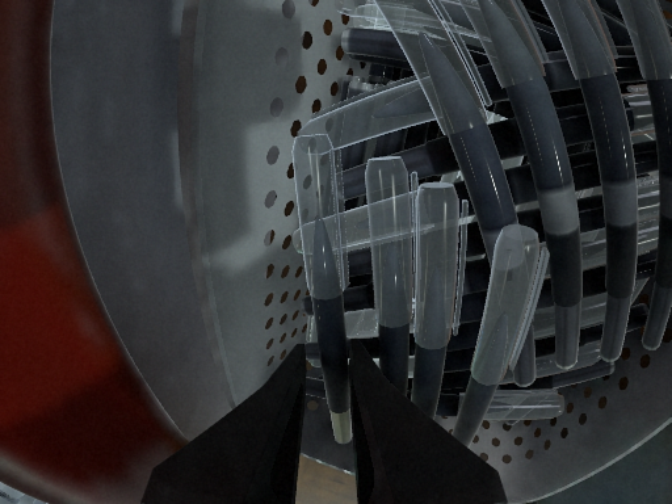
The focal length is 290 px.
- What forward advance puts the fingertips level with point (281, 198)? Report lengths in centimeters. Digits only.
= 1.0
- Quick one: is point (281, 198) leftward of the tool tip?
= Yes
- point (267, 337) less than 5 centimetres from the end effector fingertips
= Yes
